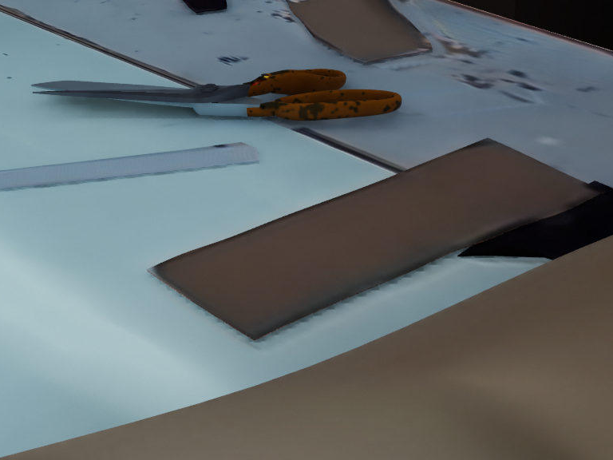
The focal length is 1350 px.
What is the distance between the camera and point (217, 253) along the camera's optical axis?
0.874m

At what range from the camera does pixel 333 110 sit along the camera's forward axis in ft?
3.405

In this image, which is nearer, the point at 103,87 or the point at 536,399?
the point at 536,399

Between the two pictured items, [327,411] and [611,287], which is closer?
[327,411]

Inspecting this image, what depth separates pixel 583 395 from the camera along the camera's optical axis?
0.467 meters

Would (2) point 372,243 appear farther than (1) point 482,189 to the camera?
No

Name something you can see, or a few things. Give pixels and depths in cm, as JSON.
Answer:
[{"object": "long pale strip", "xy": [104, 165], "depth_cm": 98.0}, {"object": "small brown strip", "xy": [294, 257], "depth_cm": 87.1}, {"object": "orange handled scissors", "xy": [311, 87], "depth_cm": 107.9}]

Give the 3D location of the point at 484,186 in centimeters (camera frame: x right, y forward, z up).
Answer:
(12.6, 95.7, 3.1)

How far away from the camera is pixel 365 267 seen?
2.824ft

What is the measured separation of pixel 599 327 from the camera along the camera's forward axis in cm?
51.9

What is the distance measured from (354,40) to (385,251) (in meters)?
0.360

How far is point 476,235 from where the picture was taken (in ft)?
2.942

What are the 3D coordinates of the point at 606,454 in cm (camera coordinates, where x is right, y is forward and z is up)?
(9.6, 43.2, -7.2)

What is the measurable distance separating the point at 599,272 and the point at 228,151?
1.546 feet

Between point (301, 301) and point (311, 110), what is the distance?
0.251 m

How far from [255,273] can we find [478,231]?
0.158 metres

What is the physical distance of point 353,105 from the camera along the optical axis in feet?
3.405

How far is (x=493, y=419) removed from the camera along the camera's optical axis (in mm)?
446
